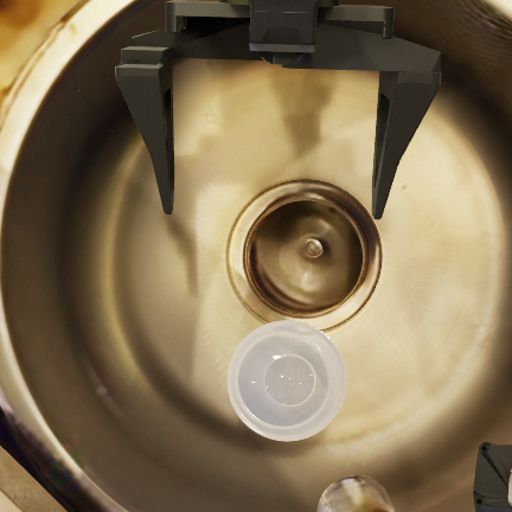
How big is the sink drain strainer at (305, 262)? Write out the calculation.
Actual span ≈ 8.3 cm
Edges: (305, 200), (305, 314)
Span in the image = 314 - 200 = 114 px
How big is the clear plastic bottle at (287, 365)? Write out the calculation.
Actual span ≈ 6.7 cm
Edges: (287, 320), (287, 440)
Span in the image = 440 - 320 = 120 px
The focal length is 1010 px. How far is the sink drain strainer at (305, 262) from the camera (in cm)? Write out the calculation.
Distance from the camera = focal length × actual span / span in the image = 1010 × 8.3 / 114 = 73.5 cm
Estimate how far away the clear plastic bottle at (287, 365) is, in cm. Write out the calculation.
Distance from the camera = focal length × actual span / span in the image = 1010 × 6.7 / 120 = 56.4 cm
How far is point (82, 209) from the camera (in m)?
0.715
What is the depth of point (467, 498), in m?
0.610
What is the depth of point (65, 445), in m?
0.580
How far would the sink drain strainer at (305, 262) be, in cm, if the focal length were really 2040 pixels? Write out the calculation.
Distance from the camera = focal length × actual span / span in the image = 2040 × 8.3 / 114 = 148.5 cm
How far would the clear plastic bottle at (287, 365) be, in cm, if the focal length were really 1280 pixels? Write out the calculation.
Distance from the camera = focal length × actual span / span in the image = 1280 × 6.7 / 120 = 71.5 cm
